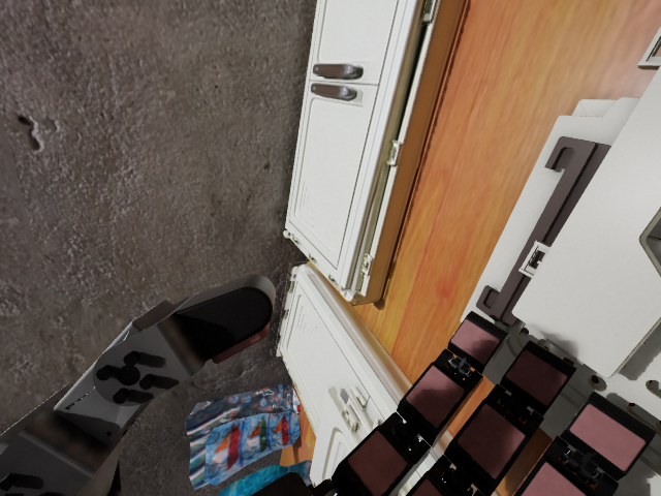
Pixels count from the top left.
### Please tell me whether the long rectangular panel at column 423, row 22 or the blue patterned pack at column 224, row 450 is farther from the camera.
the blue patterned pack

### How far away from the viewer does point column 70, row 407 sit?
9.2 cm

### Estimate the distance between the camera and the long white plastic bracket at column 611, row 285.
15.5 cm

### How much distance lies between the white door panel at column 354, row 43 and the long rectangular panel at column 423, row 22, point to point?
8.4 cm

### Hey, which is nearer the camera, the white door panel at column 354, row 43 or point column 533, row 372?
point column 533, row 372

